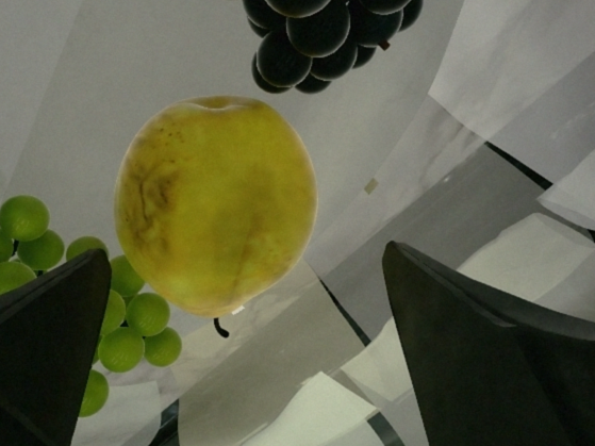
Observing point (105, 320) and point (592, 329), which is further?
point (105, 320)

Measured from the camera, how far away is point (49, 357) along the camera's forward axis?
0.105 metres

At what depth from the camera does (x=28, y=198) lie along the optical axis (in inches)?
6.43

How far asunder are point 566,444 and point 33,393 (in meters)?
0.104

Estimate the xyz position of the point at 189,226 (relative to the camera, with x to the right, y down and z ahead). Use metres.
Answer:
(-0.032, 0.001, 0.131)

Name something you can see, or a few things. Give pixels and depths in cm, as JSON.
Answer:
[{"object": "yellow fake fruit", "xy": [181, 229], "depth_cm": 13.1}]

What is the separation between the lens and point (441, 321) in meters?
0.110

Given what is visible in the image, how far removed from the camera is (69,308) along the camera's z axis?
0.115 meters

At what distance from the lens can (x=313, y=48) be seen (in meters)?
0.121

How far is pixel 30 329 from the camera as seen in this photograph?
0.314ft

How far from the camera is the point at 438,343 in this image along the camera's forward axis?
11.2cm

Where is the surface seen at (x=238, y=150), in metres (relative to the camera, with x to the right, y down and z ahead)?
(-0.018, -0.022, 0.131)

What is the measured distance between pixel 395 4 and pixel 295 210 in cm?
6.4

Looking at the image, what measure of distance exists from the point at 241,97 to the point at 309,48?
0.126 feet

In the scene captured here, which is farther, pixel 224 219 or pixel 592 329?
pixel 224 219

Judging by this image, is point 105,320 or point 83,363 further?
point 105,320

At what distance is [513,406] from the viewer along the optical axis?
8.2 cm

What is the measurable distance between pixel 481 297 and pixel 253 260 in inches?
2.68
